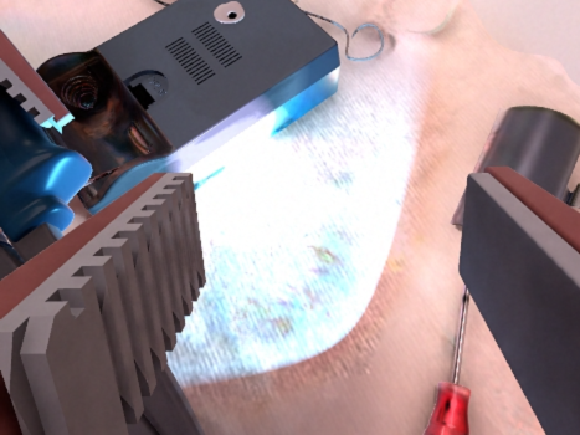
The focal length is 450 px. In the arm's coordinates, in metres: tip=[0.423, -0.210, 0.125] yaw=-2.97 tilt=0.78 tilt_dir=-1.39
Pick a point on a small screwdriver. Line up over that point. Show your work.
Small screwdriver: at (452, 419)
Going straight down, the gripper lands at: (333, 327)
Error right in the picture ≈ 0.040 m
Error up in the picture ≈ -0.033 m
Picture right, in the arm's axes = (cos(yaw), sin(yaw)) = (cos(-2.97), sin(-2.97)) = (-0.985, -0.171)
Picture up, in the arm's axes = (-sin(yaw), cos(yaw)) = (0.171, -0.985)
Move = error right × picture right + error up × picture up = 0.040 × (-0.985, -0.171) + (-0.033) × (0.171, -0.985) = (-0.045, 0.026) m
Goal = tip + move = (0.423, -0.210) + (-0.045, 0.026) = (0.378, -0.184) m
Length of the move = √((-0.045)² + 0.026²) = 0.052 m
Lined up before the move (within 0.02 m)? 0.052 ≥ 0.02, so no
